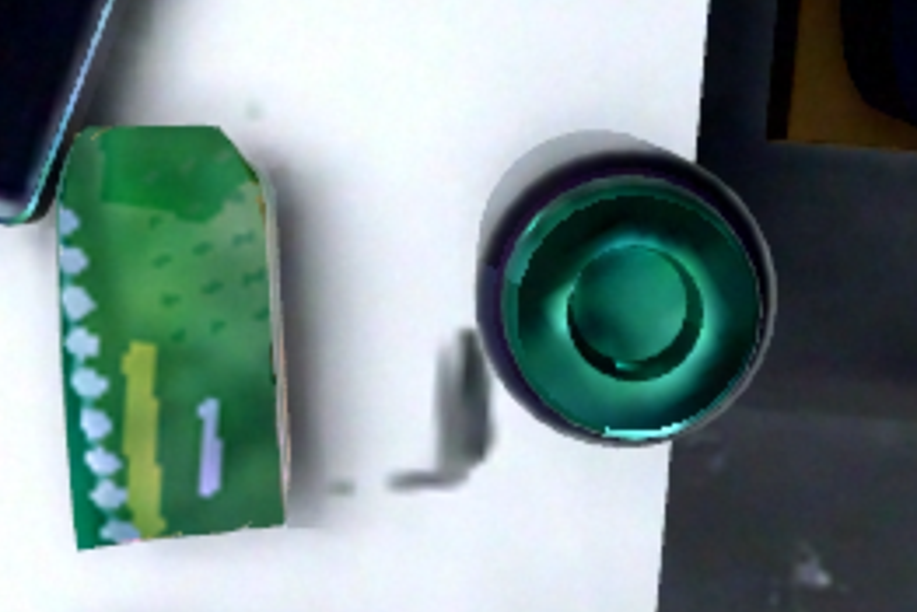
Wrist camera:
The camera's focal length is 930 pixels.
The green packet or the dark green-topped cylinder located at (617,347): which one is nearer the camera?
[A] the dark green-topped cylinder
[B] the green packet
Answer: A
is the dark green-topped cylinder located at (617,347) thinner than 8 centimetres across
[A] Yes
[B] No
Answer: A
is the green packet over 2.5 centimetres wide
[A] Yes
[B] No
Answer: A
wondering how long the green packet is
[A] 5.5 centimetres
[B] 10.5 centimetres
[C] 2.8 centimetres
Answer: B
